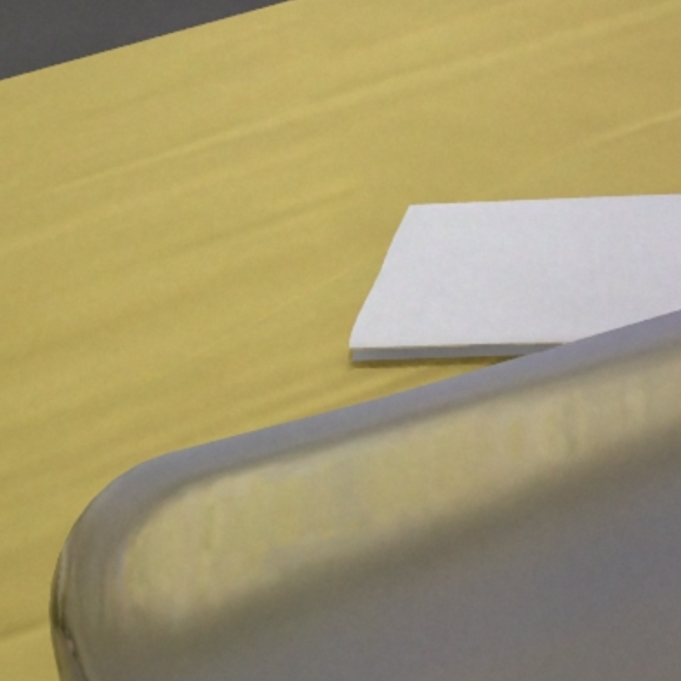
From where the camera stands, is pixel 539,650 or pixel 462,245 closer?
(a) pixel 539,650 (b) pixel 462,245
a
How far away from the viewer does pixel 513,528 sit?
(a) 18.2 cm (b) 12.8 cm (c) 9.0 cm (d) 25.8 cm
d
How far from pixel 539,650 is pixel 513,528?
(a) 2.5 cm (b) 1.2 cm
b
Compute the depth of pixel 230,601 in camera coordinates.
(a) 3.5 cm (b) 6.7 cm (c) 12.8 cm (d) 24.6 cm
d
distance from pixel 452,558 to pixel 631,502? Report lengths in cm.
1.9 cm
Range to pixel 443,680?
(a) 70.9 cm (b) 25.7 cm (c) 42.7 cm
b
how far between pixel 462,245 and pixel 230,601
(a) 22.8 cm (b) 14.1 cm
a
